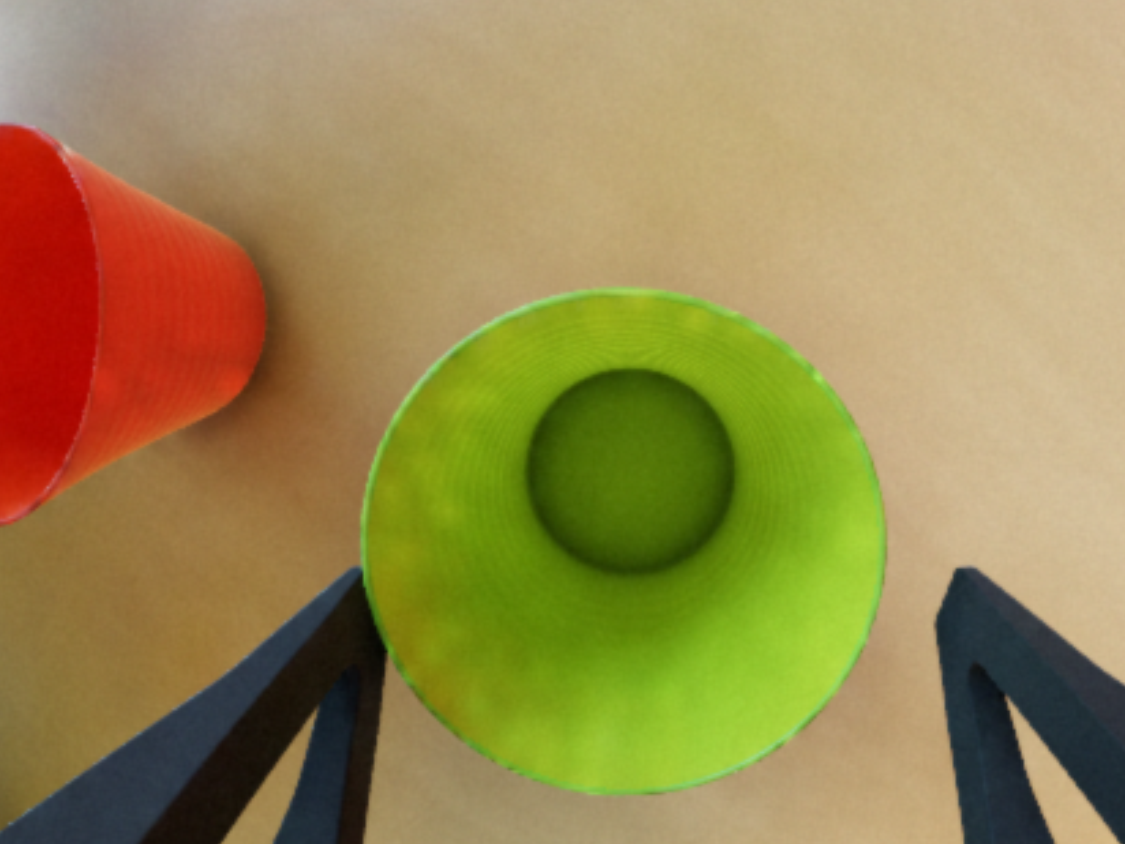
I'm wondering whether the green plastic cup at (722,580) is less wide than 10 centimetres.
Yes

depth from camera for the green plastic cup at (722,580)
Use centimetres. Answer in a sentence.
The green plastic cup at (722,580) has a depth from the camera of 16.2 centimetres.

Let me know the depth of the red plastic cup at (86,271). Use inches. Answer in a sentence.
The camera sees the red plastic cup at (86,271) at a depth of 6.0 inches.

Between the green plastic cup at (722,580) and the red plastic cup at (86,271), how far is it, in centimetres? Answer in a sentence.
The distance from the red plastic cup at (86,271) to the green plastic cup at (722,580) is 18.3 centimetres.

